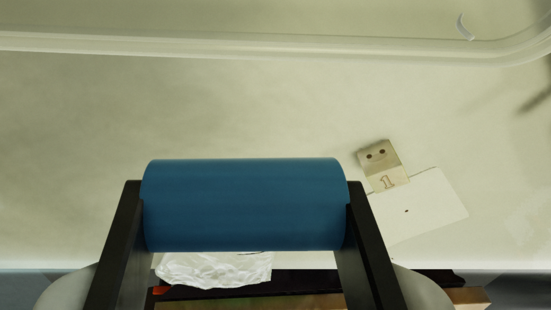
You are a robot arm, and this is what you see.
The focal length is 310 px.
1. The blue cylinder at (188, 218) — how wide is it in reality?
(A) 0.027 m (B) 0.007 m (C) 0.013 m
A
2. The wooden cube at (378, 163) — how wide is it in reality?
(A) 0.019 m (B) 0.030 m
B
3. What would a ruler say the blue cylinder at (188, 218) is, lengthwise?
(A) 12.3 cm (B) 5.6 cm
B
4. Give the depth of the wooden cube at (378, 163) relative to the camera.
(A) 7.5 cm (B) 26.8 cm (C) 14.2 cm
B
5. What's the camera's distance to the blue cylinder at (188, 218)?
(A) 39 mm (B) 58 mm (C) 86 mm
C
